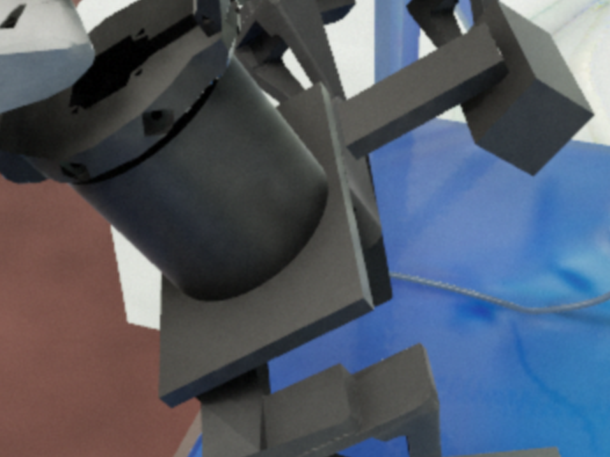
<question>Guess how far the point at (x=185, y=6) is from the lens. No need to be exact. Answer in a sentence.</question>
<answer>It's 10 in away.</answer>
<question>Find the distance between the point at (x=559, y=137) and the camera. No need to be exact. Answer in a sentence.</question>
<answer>It's 10 in away.</answer>
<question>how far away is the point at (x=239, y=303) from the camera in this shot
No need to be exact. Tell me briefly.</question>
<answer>Maybe 11 in.</answer>
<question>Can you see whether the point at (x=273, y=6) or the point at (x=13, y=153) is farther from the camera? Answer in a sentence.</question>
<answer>I think the point at (x=273, y=6).</answer>
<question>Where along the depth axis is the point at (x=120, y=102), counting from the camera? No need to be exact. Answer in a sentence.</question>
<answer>It's 9 in away.</answer>
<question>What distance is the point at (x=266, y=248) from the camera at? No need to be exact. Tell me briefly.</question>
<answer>Maybe 10 in.</answer>
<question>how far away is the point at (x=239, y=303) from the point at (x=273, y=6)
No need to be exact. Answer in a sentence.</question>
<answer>I get 7 in.</answer>
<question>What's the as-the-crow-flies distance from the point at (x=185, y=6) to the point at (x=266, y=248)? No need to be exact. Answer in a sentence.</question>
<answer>That's roughly 3 in.</answer>
